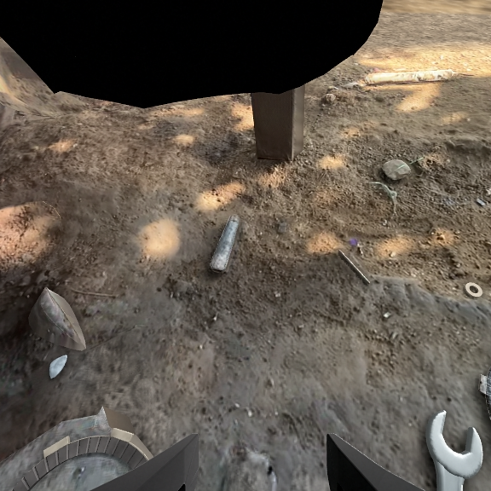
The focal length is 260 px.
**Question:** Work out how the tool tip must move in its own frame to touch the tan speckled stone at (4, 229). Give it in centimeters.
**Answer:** left: 34.6 centimeters, up: 10.3 centimeters and forward: 24.1 centimeters

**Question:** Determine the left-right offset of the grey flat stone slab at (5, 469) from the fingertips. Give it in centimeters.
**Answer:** left: 18.4 centimeters

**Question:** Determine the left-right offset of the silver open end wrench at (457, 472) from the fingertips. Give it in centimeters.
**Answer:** right: 15.3 centimeters

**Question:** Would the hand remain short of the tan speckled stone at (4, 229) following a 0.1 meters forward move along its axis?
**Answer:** yes

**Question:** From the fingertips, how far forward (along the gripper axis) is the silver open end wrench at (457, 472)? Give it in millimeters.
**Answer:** 117 millimeters

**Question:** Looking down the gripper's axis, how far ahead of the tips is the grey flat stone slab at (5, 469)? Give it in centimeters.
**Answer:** 9.0 centimeters

